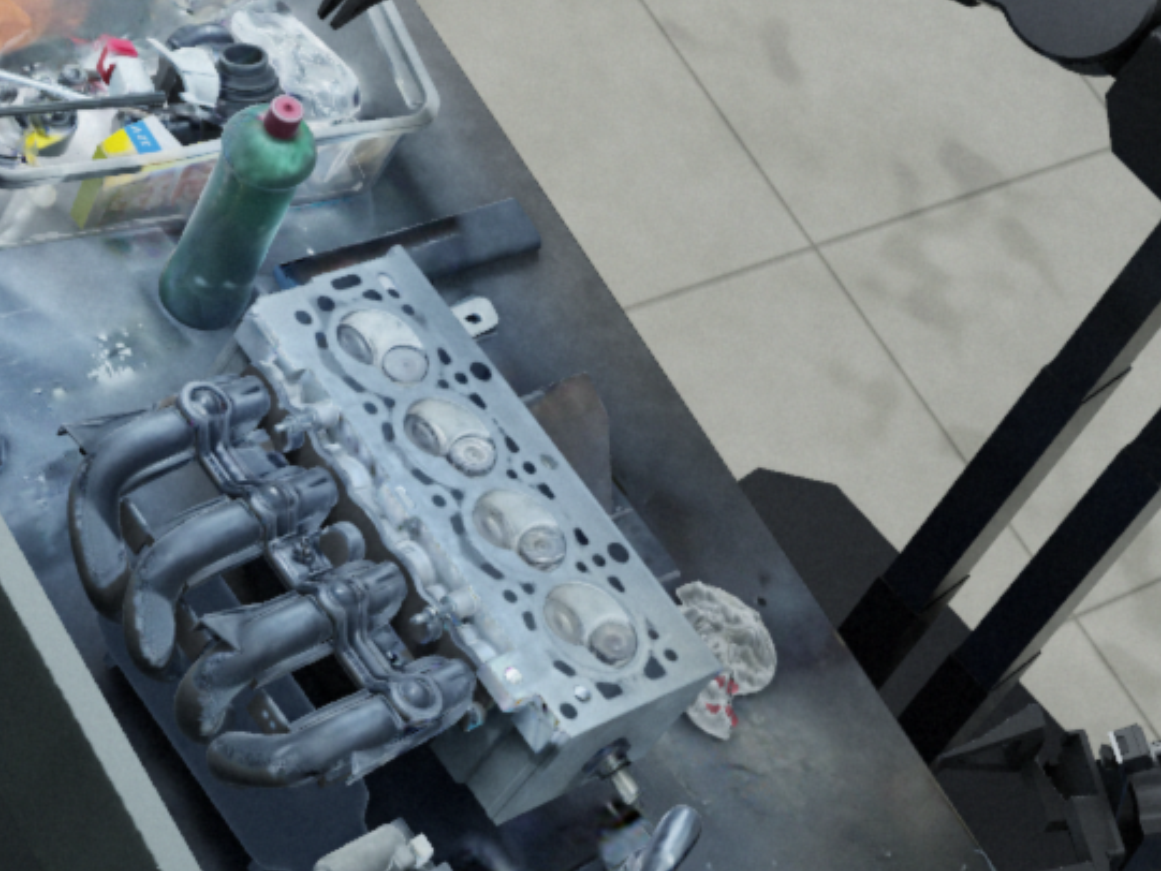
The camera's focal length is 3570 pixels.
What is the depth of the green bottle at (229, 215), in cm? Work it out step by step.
Actual size ≈ 6.2 cm
Opposite edges: (199, 200), (274, 238)
Apparent size = sqrt((274 - 199)^2 + (238 - 200)^2) = 84 px
Depth = focal length * actual size / apparent size = 3570 * 6.2 / 84 = 263.5 cm
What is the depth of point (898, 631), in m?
3.217
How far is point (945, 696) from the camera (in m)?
3.207
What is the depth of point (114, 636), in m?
2.446
